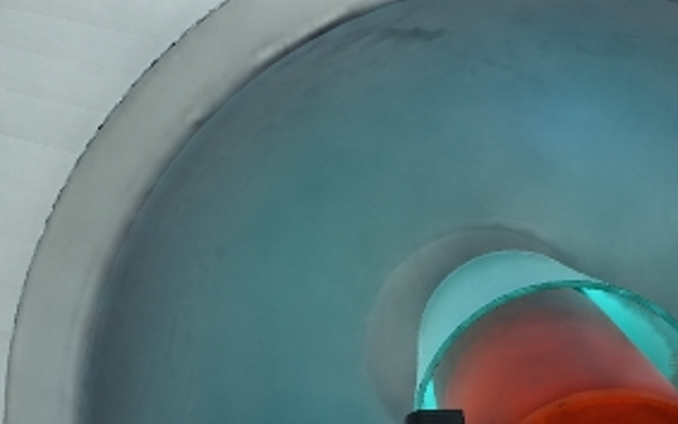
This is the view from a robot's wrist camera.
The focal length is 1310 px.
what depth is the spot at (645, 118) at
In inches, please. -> 9.6 inches
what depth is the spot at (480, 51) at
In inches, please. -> 9.2 inches
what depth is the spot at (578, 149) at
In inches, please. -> 10.0 inches
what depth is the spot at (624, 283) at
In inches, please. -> 10.5 inches
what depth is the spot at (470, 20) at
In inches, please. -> 8.8 inches
